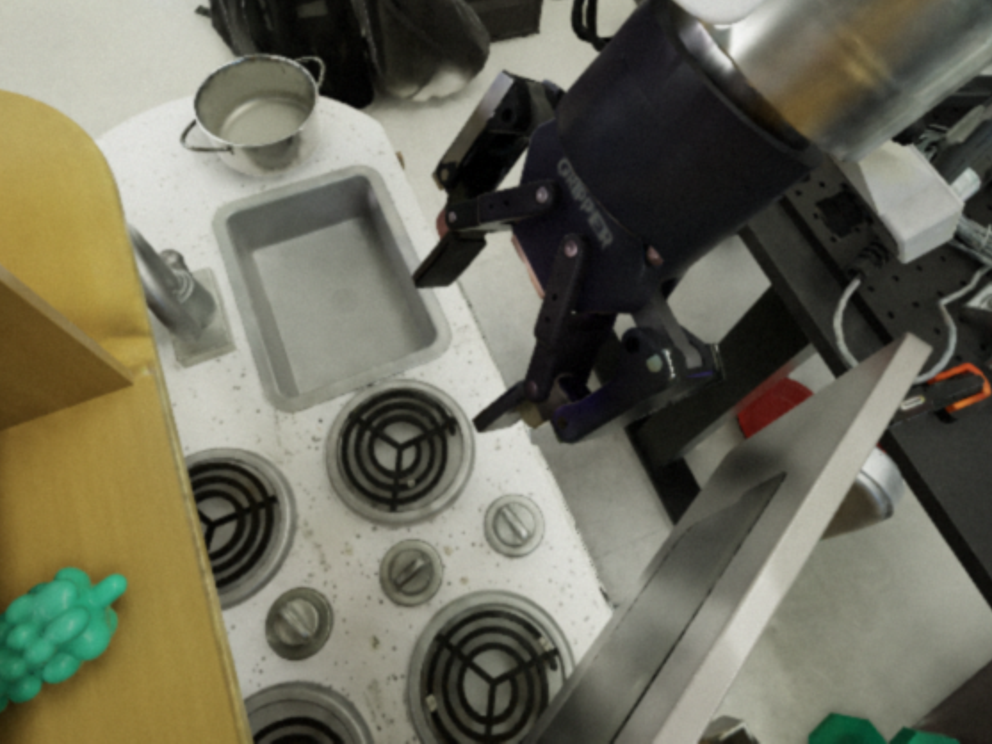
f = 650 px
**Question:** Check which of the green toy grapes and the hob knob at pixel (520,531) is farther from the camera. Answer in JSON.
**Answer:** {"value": "hob knob"}

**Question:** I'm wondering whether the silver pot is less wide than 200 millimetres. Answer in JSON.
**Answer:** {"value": true}

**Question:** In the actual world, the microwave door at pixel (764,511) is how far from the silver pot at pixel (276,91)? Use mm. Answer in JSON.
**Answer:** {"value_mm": 721}

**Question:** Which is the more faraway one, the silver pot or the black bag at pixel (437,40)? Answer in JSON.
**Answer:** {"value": "black bag"}

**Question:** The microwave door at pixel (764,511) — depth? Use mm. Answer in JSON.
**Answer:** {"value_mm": 210}

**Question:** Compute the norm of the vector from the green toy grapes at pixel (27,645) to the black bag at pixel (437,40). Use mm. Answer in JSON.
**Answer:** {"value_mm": 1292}

